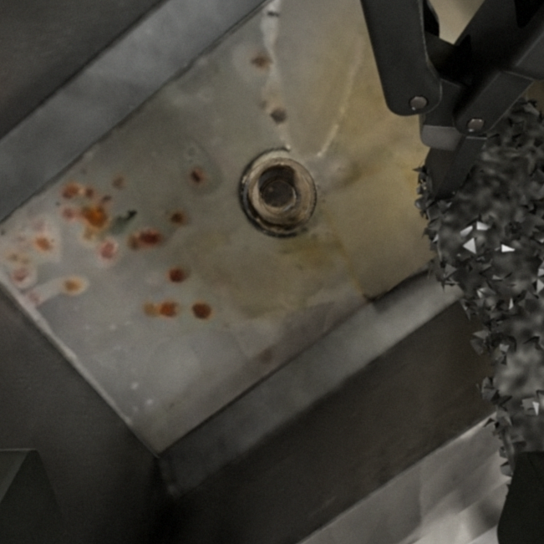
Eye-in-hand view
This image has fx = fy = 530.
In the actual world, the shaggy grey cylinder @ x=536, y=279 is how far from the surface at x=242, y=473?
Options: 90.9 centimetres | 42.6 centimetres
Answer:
42.6 centimetres
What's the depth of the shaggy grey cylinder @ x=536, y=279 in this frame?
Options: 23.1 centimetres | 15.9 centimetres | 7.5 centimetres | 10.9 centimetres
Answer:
15.9 centimetres
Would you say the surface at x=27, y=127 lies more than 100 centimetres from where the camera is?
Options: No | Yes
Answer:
No
